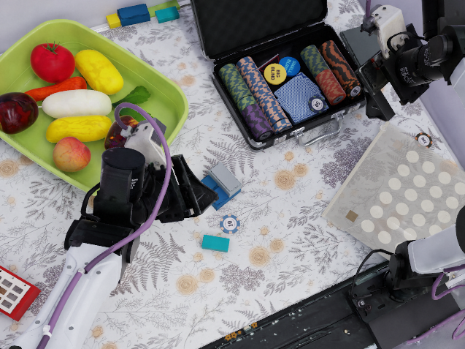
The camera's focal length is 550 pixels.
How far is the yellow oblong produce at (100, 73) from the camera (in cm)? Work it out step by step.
Actual size ≈ 11.0 cm
Edges: (83, 50), (115, 93)
Size in pixels = √((115 − 83)² + (93 − 50)²) = 54 px
Distance = focal length × actual size ÷ size in pixels = 550 × 11.0 ÷ 54 = 112.0 cm
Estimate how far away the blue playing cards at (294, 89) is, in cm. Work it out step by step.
Actual size ≈ 5.6 cm
Edges: (288, 81), (304, 100)
Size in pixels = √((304 − 288)² + (100 − 81)²) = 25 px
Distance = focal length × actual size ÷ size in pixels = 550 × 5.6 ÷ 25 = 123.2 cm
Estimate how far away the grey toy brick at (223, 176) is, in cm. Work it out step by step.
Actual size ≈ 6.6 cm
Edges: (213, 166), (236, 191)
Size in pixels = √((236 − 213)² + (191 − 166)²) = 34 px
Distance = focal length × actual size ÷ size in pixels = 550 × 6.6 ÷ 34 = 106.8 cm
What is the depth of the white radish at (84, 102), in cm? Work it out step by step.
Actual size ≈ 20.1 cm
Edges: (41, 105), (147, 98)
Size in pixels = √((147 − 41)² + (105 − 98)²) = 106 px
Distance = focal length × actual size ÷ size in pixels = 550 × 20.1 ÷ 106 = 104.3 cm
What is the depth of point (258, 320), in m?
1.03
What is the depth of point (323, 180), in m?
1.14
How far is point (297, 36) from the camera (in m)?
1.21
